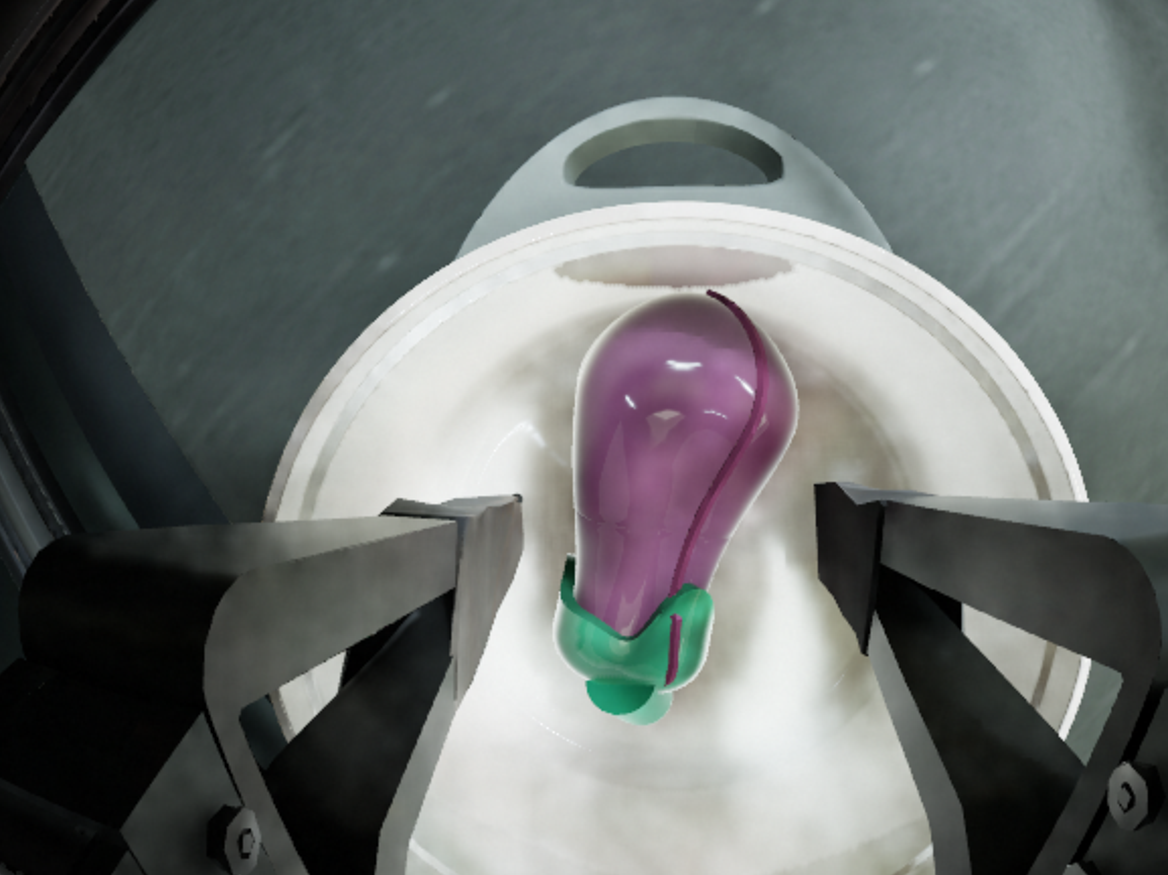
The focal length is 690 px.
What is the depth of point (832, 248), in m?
0.079
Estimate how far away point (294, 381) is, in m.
0.137
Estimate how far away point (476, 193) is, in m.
0.135
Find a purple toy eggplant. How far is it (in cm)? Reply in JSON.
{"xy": [697, 408], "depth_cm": 10.0}
